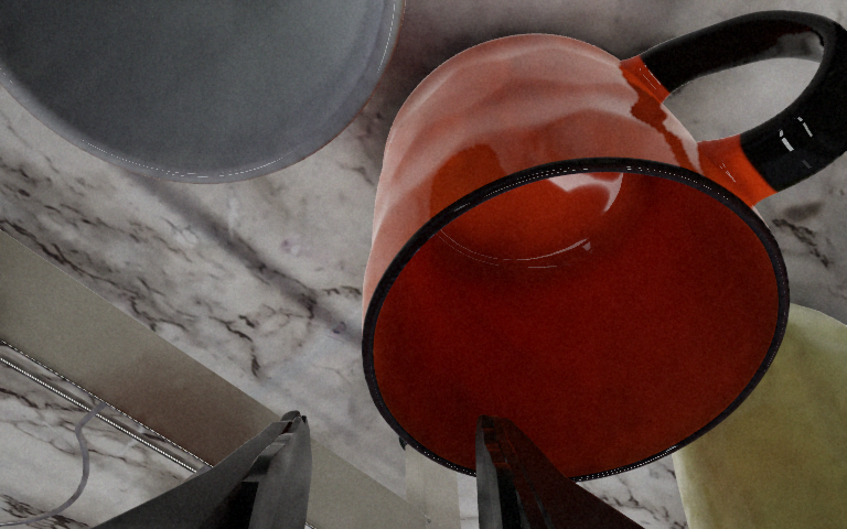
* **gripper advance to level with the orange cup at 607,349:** 5.1 centimeters.
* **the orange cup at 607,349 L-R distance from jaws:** Right: 5.4 centimeters.
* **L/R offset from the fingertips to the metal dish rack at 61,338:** Left: 8.2 centimeters.
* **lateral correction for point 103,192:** Left: 9.7 centimeters.
